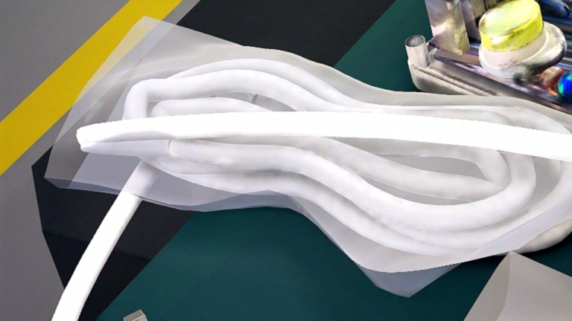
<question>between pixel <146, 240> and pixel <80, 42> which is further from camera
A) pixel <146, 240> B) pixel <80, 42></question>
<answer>B</answer>
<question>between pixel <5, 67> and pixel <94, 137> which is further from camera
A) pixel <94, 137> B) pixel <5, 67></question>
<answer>B</answer>
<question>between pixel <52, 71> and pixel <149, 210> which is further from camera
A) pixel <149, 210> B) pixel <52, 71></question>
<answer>B</answer>
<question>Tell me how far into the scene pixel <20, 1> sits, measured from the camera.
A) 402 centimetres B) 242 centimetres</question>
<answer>B</answer>
